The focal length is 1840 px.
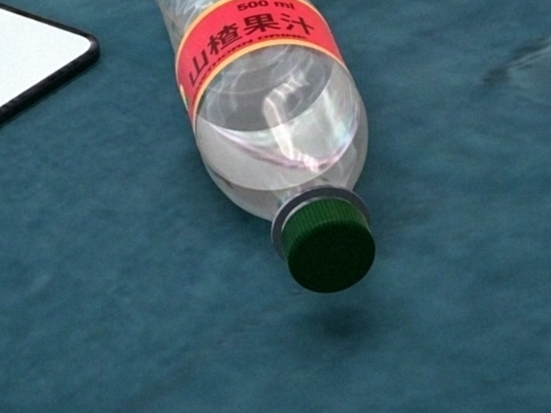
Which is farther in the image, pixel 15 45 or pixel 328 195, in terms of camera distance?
pixel 15 45

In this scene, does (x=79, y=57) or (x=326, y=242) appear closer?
(x=326, y=242)

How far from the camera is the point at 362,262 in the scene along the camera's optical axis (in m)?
0.606

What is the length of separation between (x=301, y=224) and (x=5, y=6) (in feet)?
0.891

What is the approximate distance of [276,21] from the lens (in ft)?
2.218

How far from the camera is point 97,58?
783 millimetres

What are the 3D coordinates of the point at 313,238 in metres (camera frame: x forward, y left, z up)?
(0.597, -0.012, -0.010)

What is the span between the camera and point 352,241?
601 mm

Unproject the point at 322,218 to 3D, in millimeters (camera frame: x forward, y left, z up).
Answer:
(597, -15, -4)

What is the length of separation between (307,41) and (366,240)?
0.098m

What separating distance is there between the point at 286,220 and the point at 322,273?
0.022 m

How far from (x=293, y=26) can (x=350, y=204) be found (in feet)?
0.315

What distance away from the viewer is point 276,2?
2.258 feet

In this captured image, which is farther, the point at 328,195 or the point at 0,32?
the point at 0,32

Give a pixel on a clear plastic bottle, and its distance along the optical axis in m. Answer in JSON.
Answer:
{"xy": [261, 82], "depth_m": 0.645}

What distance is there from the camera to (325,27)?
27.41 inches

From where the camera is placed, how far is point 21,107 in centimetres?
75.3

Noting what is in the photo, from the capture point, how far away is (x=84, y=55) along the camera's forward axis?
0.778 m
